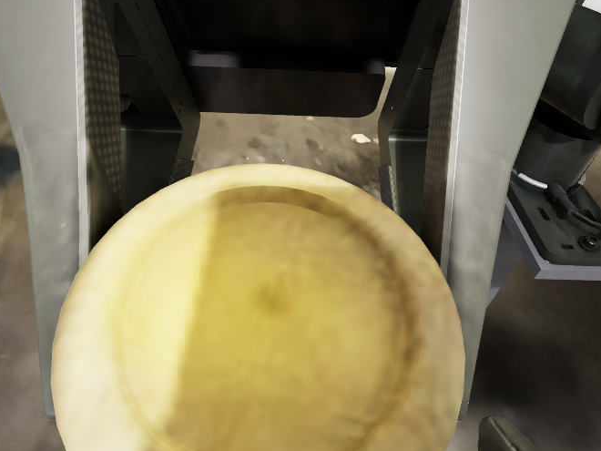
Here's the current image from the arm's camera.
Aligning the claw with point [415, 69] in the gripper's frame takes 2.2 cm right and 8.4 cm up.
From the end effector fingertips to point [412, 121] it is 8.0 cm.
From the look of it, point [415, 69] is 7.4 cm from the camera.
